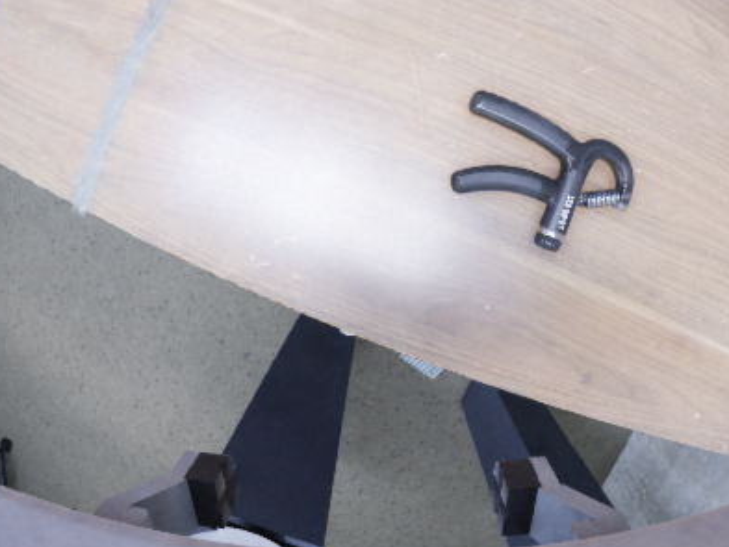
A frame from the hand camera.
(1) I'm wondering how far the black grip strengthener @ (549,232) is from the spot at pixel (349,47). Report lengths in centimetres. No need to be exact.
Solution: 22 cm.
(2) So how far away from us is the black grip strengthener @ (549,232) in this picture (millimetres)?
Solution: 360 mm.
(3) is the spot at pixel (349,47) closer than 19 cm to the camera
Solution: No.
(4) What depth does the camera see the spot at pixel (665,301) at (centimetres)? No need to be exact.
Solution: 39 cm.
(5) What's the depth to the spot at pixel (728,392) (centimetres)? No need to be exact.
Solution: 41 cm.
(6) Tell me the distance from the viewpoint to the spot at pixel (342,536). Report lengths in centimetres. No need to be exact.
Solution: 147 cm.
